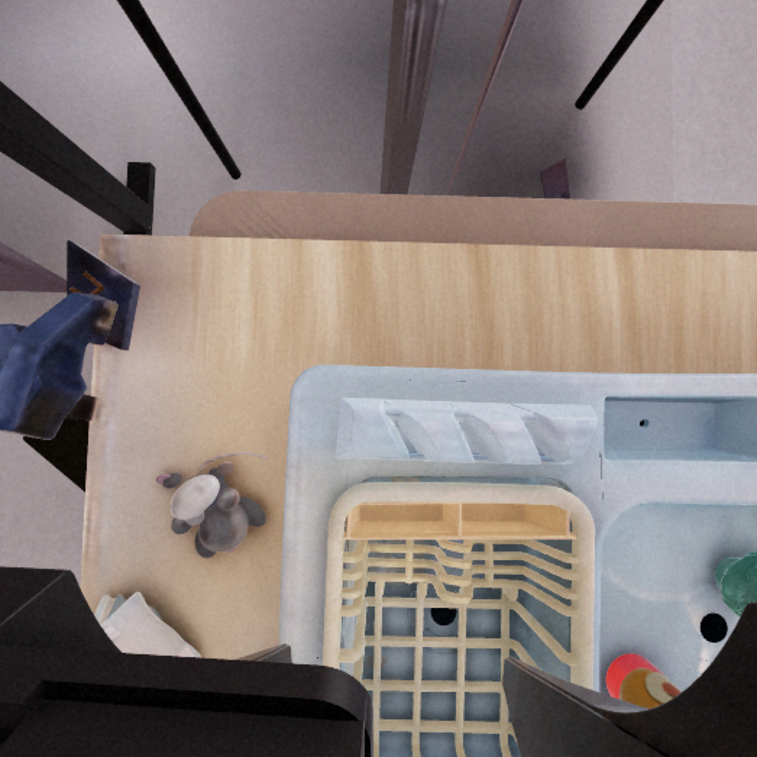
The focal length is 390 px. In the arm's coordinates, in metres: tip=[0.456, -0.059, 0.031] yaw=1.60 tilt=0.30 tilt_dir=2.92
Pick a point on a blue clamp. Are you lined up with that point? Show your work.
Blue clamp: at (7, 359)
Going straight down, the gripper lands at: (385, 551)
Gap right in the image ≈ -0.209 m
Gap up in the image ≈ 0.110 m
Image right, in the arm's axes = (cos(yaw), sin(yaw)) = (cos(1.60), sin(1.60)) = (-0.029, 1.000)
Image up, in the arm's axes = (-sin(yaw), cos(yaw)) = (-1.000, -0.029)
Move = gap right × image right + gap up × image up = -0.209 × (-0.029, 1.000) + 0.110 × (-1.000, -0.029) = (-0.104, -0.212) m
Goal = tip + move = (0.456, -0.059) + (-0.104, -0.212) = (0.352, -0.271) m
Length of the move = √((-0.104)² + (-0.212)²) = 0.236 m
Lined up (within 0.02 m)? 0.236 ≥ 0.02, so no
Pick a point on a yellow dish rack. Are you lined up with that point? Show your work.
Yellow dish rack: at (517, 507)
Going straight down, the gripper lands at: (385, 551)
Gap right in the image ≈ 0.079 m
Gap up in the image ≈ 0.025 m
Image right, in the arm's axes = (cos(yaw), sin(yaw)) = (cos(1.60), sin(1.60)) = (-0.029, 1.000)
Image up, in the arm's axes = (-sin(yaw), cos(yaw)) = (-1.000, -0.029)
Move = gap right × image right + gap up × image up = 0.079 × (-0.029, 1.000) + 0.025 × (-1.000, -0.029) = (-0.027, 0.078) m
Goal = tip + move = (0.456, -0.059) + (-0.027, 0.078) = (0.429, 0.019) m
Length of the move = √((-0.027)² + 0.078²) = 0.083 m
Lined up (within 0.02 m)? 0.083 ≥ 0.02, so no
